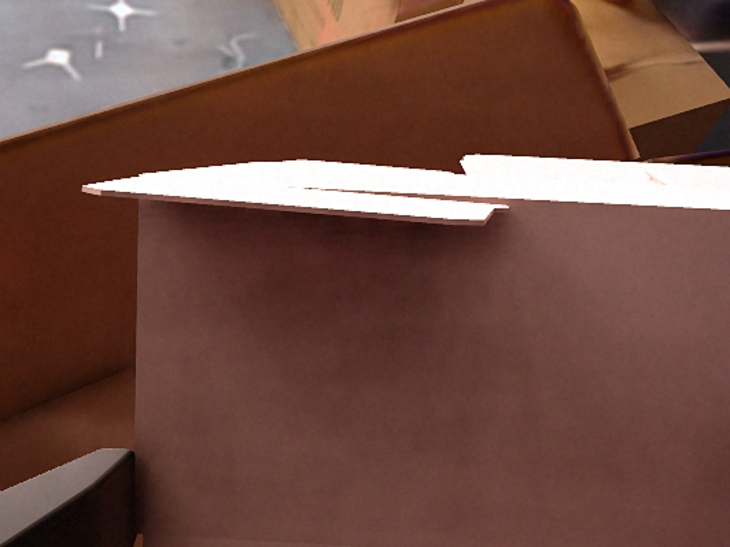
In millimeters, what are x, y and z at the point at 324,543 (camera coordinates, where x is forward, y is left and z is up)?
(108, 5, -32)

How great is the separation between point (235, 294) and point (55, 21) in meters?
1.54

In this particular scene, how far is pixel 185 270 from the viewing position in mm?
104

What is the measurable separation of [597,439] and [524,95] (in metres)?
0.23

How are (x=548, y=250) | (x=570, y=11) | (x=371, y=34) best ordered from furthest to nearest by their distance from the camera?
1. (x=570, y=11)
2. (x=371, y=34)
3. (x=548, y=250)

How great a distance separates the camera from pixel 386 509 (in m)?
0.11

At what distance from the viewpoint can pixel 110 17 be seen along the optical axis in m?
1.54

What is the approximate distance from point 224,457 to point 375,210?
0.04 meters

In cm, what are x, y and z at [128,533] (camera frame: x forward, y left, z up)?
(10.6, 2.7, -3.0)

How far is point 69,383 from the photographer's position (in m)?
0.29

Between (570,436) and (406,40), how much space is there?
8.08 inches

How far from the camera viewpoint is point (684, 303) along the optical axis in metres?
0.10

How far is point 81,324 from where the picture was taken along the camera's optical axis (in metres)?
0.28

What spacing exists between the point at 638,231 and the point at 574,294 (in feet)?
0.03

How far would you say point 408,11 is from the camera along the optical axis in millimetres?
1288

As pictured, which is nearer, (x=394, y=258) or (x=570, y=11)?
(x=394, y=258)

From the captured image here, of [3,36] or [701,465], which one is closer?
[701,465]

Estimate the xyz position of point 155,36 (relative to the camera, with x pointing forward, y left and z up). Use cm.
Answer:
(154.2, 35.8, 40.6)

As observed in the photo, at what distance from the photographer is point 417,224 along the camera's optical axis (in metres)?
0.10

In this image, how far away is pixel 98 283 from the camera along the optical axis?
0.915 feet

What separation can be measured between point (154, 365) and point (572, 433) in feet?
0.16

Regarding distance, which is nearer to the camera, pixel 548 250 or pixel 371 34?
pixel 548 250

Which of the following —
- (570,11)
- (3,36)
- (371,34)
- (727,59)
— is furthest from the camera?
(727,59)
